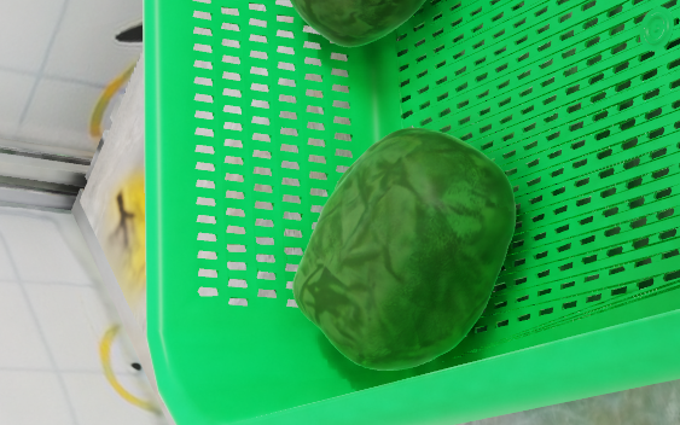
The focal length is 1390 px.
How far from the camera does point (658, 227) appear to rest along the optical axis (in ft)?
1.49

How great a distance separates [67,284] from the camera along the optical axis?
843 millimetres

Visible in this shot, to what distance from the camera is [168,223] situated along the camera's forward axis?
54.0 cm

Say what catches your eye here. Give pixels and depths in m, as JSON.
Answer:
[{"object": "green plastic basket", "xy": [253, 351], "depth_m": 0.535}, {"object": "green produce", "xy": [420, 204], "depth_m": 0.483}]

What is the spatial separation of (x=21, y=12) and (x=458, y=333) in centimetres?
44.4

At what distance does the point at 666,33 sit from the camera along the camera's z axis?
46.2 cm

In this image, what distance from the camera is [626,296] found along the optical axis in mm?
463

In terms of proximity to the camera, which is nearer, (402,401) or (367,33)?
(402,401)

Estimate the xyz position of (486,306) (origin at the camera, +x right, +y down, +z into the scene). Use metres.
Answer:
(0.054, 0.034, 0.511)

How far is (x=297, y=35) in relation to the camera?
23.08 inches

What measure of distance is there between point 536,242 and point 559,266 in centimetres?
1.5

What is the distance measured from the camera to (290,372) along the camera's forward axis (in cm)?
53.2

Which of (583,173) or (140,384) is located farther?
(140,384)

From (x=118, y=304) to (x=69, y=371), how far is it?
5.7 centimetres

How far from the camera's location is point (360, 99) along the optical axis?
1.935 ft

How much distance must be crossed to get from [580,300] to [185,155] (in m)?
0.17

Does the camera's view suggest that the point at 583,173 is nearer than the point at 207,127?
Yes

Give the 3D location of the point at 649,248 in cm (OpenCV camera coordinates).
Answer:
(10.2, 1.2, 45.7)
